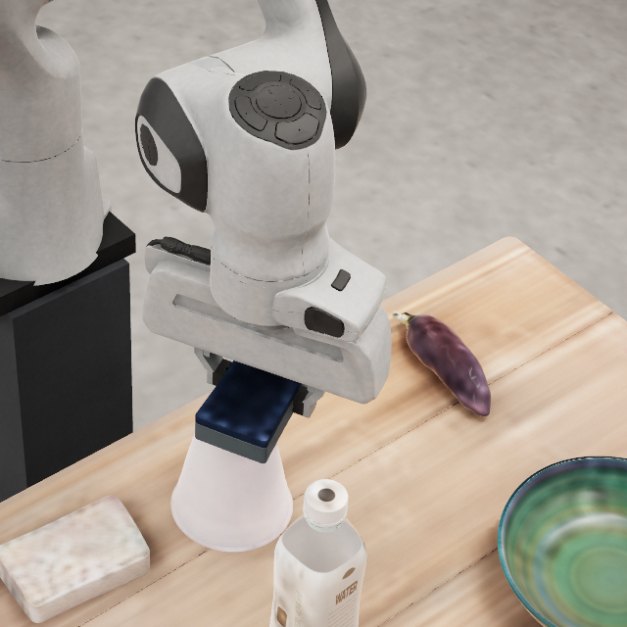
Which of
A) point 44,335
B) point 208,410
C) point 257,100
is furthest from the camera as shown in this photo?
point 44,335

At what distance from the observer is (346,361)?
1.256m

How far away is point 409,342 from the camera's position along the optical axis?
1.592 m

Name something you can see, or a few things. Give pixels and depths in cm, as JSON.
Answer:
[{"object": "translucent bottle", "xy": [322, 586], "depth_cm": 119.6}, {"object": "off-white sponge", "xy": [111, 539], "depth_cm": 138.2}]

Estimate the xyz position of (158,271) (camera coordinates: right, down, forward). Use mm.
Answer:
(-120, -32, 1275)

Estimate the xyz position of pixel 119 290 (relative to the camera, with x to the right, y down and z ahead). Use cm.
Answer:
(-20.0, -2.4, 169.6)

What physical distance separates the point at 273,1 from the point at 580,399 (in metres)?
0.537

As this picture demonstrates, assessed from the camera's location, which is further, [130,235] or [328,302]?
[130,235]

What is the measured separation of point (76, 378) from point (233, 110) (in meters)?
0.661

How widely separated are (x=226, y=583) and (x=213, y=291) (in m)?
0.282

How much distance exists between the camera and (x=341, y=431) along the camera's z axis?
60.00 inches

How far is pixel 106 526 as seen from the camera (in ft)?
4.566

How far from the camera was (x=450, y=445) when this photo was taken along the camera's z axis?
1.519 m

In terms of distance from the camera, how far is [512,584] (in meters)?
1.343

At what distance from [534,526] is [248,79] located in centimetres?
50.2

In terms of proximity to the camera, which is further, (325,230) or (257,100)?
(325,230)

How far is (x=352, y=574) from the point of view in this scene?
1.213m

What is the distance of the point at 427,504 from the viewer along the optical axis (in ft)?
4.807
